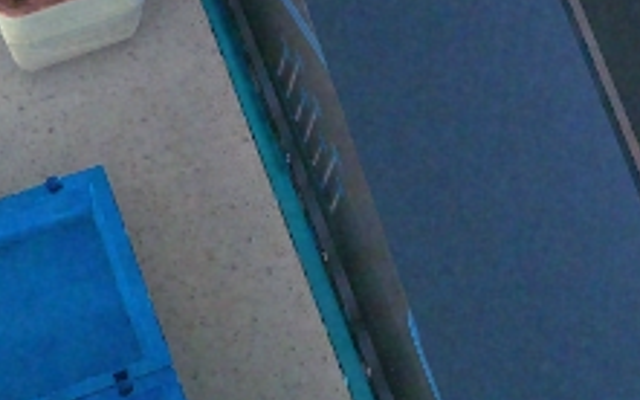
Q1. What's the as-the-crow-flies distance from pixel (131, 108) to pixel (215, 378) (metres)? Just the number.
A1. 0.21

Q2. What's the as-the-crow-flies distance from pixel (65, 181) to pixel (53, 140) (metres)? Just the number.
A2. 0.13

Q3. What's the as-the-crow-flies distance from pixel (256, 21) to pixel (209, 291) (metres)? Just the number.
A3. 0.21

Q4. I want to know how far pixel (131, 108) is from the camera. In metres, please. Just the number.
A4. 2.14

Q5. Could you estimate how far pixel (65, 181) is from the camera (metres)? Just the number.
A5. 2.01

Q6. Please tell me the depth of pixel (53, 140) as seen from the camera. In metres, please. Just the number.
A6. 2.13

